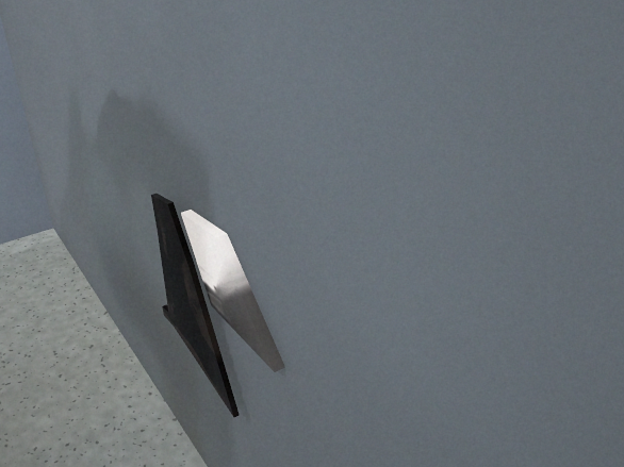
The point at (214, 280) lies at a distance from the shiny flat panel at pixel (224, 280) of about 4 centimetres.
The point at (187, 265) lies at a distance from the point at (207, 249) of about 8 centimetres.
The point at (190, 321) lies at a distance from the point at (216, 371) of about 11 centimetres.
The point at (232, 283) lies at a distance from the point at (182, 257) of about 16 centimetres.
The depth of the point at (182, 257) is 110 centimetres.
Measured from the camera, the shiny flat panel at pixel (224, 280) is 101 centimetres away.
